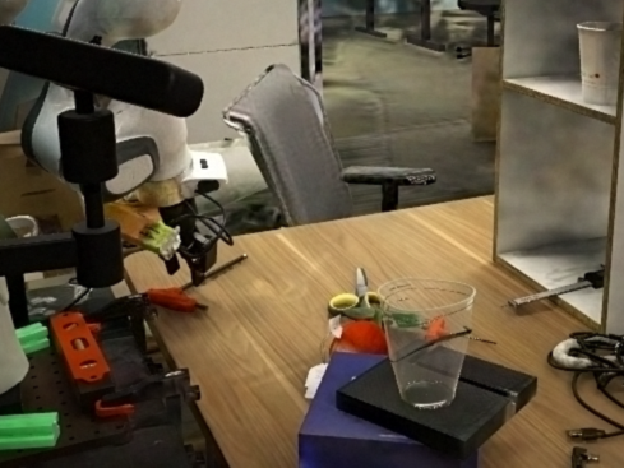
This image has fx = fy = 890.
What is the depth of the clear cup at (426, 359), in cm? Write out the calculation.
Physical size ≈ 13.0 cm
Edge pixels: (426, 278), (426, 409)
Apparent size = 409 - 278 = 131 px
Distance from the camera = focal length · physical size / apparent size = 890 · 13.0 / 131 = 88.3 cm
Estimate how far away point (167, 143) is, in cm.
119.1
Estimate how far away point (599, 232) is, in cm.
158.4
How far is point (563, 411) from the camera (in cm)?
107.0
